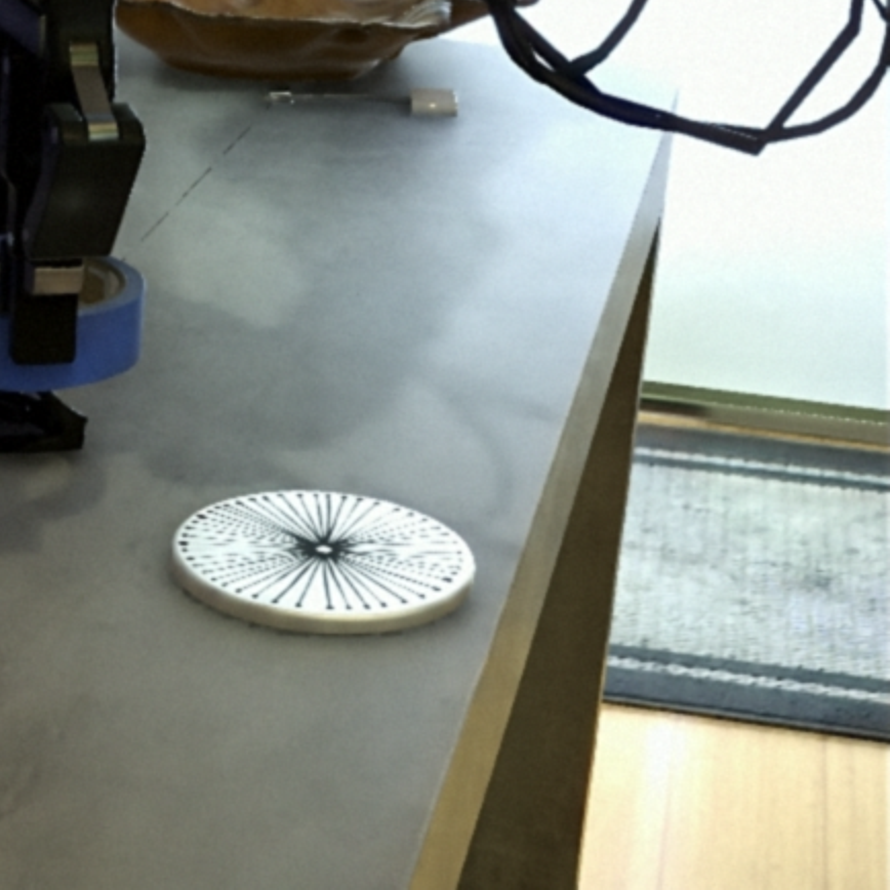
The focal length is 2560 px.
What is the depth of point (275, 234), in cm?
124.3
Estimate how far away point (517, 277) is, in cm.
120.3
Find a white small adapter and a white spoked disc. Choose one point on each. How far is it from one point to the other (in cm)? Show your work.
White small adapter: pixel (417, 101), depth ≈ 147.0 cm
White spoked disc: pixel (306, 569), depth ≈ 86.4 cm
Gap in the image plane ≈ 24.2 cm
Depth gap = 147.0 - 86.4 = 60.6 cm
Distance = √(gap in the image plane² + depth gap²) = √(24.2² + 60.6²) = 65.3 cm
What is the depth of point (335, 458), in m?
0.98
